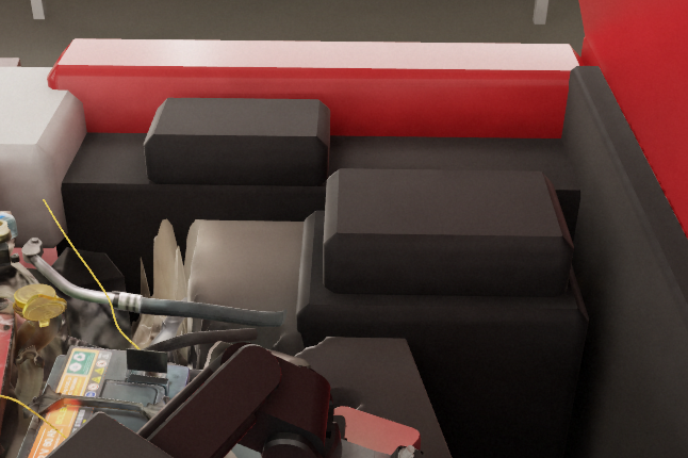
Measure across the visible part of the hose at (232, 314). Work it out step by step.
Actual size ≈ 20.9 cm
Endpoints: (138, 306), (285, 319)
Size in the image = √((285 - 138)² + (319 - 306)²) = 148 px
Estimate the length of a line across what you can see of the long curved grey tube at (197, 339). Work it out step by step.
Actual size ≈ 15.5 cm
Endpoints: (148, 346), (256, 331)
Size in the image = √((256 - 148)² + (346 - 331)²) = 109 px
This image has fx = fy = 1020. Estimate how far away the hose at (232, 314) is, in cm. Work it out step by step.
Depth = focal length · actual size / size in the image = 1020 · 20.9 / 148 = 144.0 cm
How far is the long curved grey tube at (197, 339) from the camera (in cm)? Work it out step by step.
Depth = focal length · actual size / size in the image = 1020 · 15.5 / 109 = 145.0 cm
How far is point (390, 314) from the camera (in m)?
1.52
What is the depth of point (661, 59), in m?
1.16
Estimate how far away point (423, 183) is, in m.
1.62
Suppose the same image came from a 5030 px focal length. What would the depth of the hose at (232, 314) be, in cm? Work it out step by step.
Depth = focal length · actual size / size in the image = 5030 · 20.9 / 148 = 710.3 cm
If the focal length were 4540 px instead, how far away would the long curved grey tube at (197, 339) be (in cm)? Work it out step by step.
Depth = focal length · actual size / size in the image = 4540 · 15.5 / 109 = 645.6 cm
